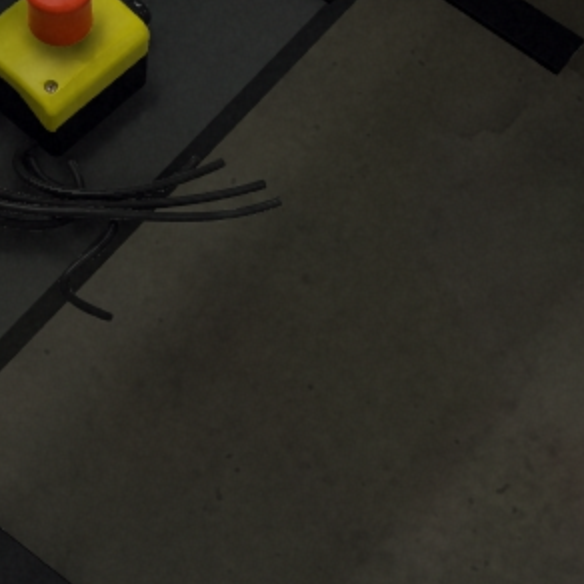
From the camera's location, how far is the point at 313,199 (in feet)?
5.921

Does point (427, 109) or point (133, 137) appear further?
point (427, 109)

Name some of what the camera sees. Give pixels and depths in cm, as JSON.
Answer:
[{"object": "yellow emergency stop box", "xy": [81, 81], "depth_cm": 82.6}]

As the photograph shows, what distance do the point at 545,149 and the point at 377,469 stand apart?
1.573 feet

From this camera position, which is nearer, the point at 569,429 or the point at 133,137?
the point at 133,137

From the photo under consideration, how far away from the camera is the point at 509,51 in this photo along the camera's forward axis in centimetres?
193.4

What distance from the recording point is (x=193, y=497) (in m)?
1.628

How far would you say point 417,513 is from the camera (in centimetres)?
165.2

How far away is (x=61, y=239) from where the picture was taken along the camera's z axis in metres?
0.843

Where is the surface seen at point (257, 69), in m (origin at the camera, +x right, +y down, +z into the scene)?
(-0.021, -0.135, 0.907)

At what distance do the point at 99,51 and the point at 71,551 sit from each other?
34.09 inches

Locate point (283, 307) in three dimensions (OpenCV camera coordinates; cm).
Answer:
(-1.0, 1.7, 173.8)

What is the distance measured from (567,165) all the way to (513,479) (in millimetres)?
419

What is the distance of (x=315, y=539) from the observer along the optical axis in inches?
63.98

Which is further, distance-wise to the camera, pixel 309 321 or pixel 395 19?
pixel 395 19

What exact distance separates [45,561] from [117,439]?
0.154 metres

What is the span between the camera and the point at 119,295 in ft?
5.640

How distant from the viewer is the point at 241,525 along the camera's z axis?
1621mm
